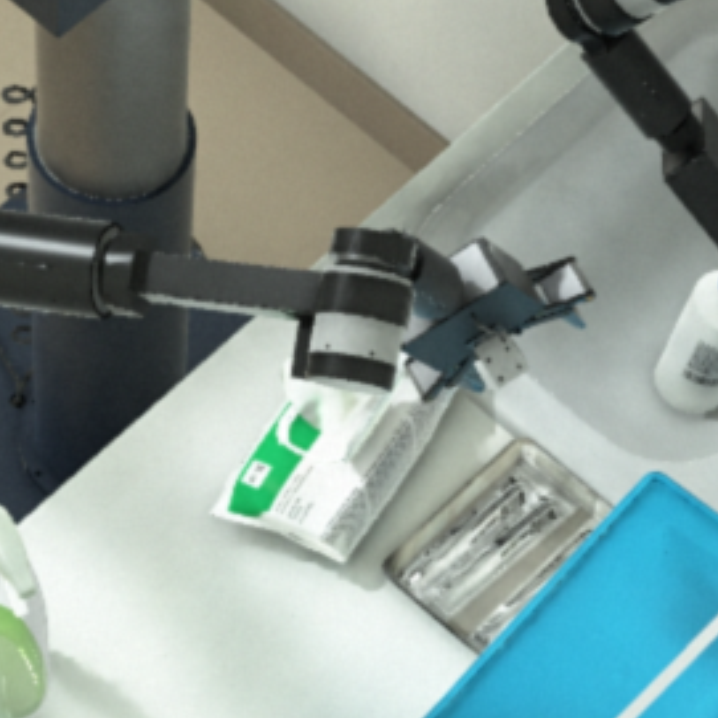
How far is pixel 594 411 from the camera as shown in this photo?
3.114m

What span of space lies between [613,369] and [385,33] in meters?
1.007

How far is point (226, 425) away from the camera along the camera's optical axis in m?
2.979

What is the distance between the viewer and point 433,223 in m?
3.080

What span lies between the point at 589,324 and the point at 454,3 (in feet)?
2.728

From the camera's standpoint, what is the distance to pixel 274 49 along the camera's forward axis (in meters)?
4.271

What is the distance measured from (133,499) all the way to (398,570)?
0.235 m

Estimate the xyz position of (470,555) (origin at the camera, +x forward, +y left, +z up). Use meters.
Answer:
(2.925, -0.095, -0.168)

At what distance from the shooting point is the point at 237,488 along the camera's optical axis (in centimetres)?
289.2

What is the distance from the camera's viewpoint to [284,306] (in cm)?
229.3

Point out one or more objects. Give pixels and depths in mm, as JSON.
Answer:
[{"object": "metal instrument tray", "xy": [570, 491], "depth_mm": 2961}]

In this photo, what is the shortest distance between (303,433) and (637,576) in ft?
1.043

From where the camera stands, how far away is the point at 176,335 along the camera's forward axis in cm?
341.3

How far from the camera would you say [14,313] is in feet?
11.773

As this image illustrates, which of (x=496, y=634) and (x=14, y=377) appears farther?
(x=14, y=377)

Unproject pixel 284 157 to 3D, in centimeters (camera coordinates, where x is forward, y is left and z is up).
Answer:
(421.3, 9.0, 24.6)
